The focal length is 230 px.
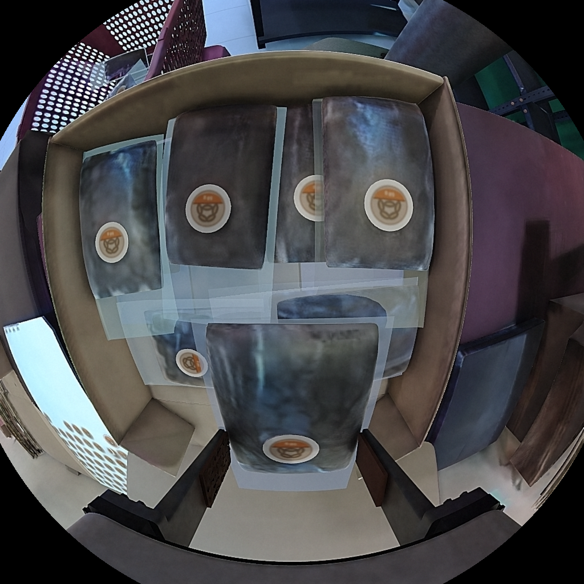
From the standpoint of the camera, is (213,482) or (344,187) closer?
(213,482)

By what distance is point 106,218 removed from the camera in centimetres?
13.7

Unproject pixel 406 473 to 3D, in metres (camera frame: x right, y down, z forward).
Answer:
(0.164, 0.259, 0.221)

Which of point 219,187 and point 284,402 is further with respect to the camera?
point 219,187

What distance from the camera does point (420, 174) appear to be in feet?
0.397

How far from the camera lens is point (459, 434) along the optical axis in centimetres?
25.1

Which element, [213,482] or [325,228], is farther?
[325,228]

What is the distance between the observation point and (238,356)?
99 millimetres

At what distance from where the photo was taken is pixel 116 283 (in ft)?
0.517

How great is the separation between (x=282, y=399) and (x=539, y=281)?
44.0 cm

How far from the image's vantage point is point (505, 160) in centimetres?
16.9

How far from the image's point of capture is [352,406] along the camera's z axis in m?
0.107

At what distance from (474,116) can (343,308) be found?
11.93 inches

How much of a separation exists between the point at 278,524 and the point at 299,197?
1.265ft

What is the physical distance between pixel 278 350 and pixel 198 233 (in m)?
0.105

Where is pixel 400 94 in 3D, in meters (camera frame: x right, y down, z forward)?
(0.081, -0.147, 0.109)

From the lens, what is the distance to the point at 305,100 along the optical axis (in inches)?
5.21
